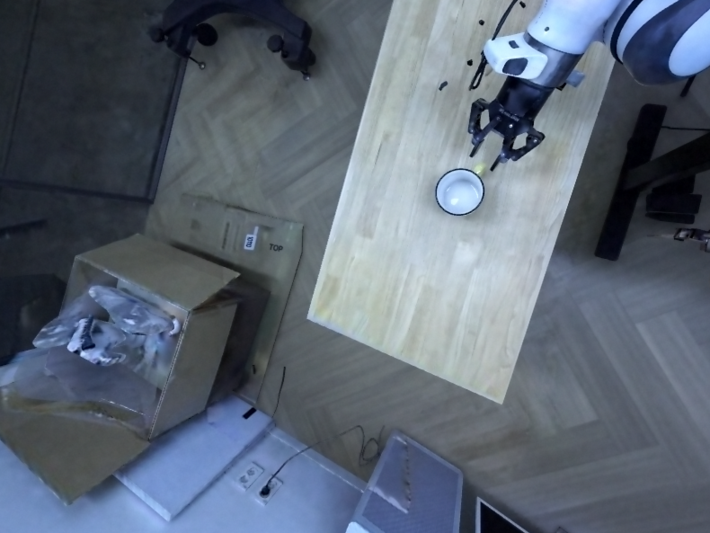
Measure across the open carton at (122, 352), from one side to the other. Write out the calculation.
Real size ≈ 85.8 cm
Opposite edges: (64, 294), (188, 418)
Apparent size = √((188 - 64)² + (418 - 294)²) = 175 px
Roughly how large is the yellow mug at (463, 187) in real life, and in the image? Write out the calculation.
Real size ≈ 9.5 cm
Opposite edges: (436, 186), (484, 189)
Apparent size = √((484 - 436)² + (189 - 186)²) = 48 px
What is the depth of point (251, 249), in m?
1.700
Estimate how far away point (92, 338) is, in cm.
127.2
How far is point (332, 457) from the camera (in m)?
1.529
